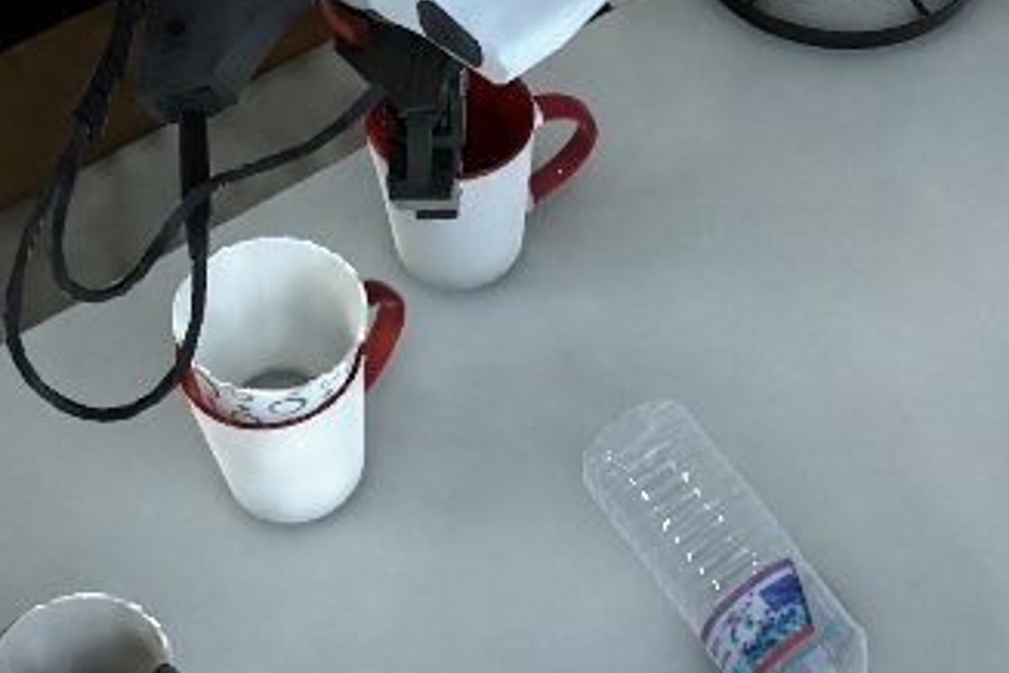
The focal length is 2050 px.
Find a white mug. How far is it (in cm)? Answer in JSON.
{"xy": [322, 476], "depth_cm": 101.5}
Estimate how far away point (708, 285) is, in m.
1.143
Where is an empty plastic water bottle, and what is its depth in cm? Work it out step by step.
Location: (797, 640)
Edges: (688, 620), (789, 541)
Span in the image = √((789 − 688)² + (620 − 541)²) = 128 px
Actual span ≈ 6.1 cm
Distance = focal length × actual span ÷ span in the image = 2050 × 6.1 ÷ 128 = 97.7 cm
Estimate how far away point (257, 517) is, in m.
1.049
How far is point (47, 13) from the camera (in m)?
2.215
